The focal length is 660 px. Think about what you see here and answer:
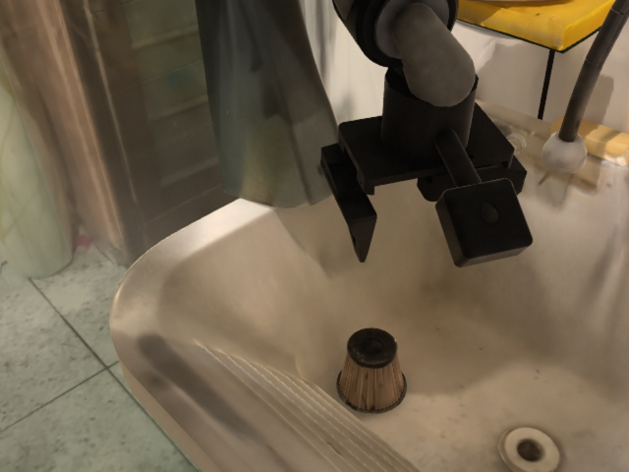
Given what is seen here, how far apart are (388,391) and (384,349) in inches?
1.72

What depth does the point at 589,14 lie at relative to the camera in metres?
0.445

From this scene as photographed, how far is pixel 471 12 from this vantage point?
0.480 meters

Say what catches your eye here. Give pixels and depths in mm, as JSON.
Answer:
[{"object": "pleated filter", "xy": [371, 377], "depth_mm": 626}, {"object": "curved tube", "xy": [556, 158], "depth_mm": 424}]

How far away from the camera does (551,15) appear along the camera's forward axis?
0.445 meters

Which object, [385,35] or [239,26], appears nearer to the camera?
[385,35]

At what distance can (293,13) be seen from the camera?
51.3cm

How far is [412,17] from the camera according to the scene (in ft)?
1.090

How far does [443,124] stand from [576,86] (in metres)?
0.080

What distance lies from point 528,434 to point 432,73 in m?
0.398

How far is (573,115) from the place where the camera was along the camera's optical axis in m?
0.404

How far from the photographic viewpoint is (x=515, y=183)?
443 millimetres

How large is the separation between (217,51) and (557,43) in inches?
9.99

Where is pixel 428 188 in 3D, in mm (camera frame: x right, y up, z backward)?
(73, 31, -428)

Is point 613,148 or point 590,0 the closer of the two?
point 590,0

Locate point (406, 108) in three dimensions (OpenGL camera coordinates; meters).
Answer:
(0.055, 0.076, -0.397)

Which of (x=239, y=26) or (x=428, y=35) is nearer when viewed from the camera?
(x=428, y=35)

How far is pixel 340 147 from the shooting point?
0.453 meters
